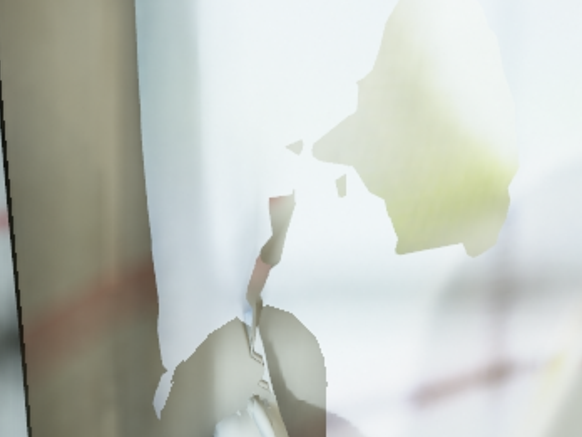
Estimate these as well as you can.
> Say how far the spot at pixel (549, 141) is from the spot at pixel (209, 87). (in millimetres) Just the number.
47
> Is the spot at pixel (549, 141) more distant from the camera than 54 millimeters?
yes
> Find the depth of the spot at pixel (554, 74). (in millimetres) Just the number.
106
> Depth reading at the spot at pixel (246, 236)? (in millimetres) Just the number.
87
> Give the 3D distance separating the spot at pixel (336, 246) and the spot at pixel (554, 74). (in millimetres) Just the number.
36
> How far would I have to move to get from the spot at pixel (246, 236) to the spot at pixel (301, 374) in a straight line? (in millimetres) Just the number.
18
> Checking: how far is the spot at pixel (301, 374) from my camera right now? (in millimetres) Just the number.
95
